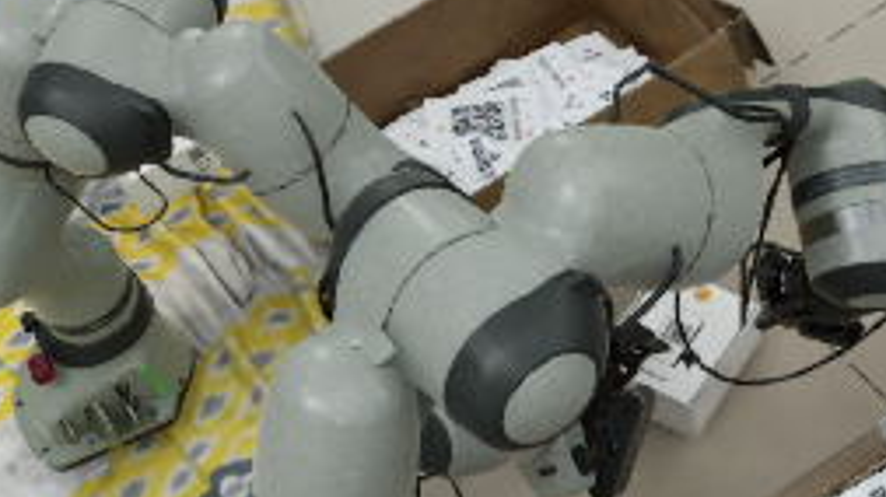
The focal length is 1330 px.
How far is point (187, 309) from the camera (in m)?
1.68
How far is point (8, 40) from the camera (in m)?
1.05
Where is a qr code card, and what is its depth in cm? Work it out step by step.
Pixel: (443, 117)
Edge pixels: (427, 131), (542, 115)
Size in pixels = √((542 − 427)² + (131 − 115)²) = 116 px
Actual size ≈ 14.7 cm
Distance = focal length × actual size / size in pixels = 1330 × 14.7 / 116 = 168.5 cm
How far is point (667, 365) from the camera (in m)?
1.43
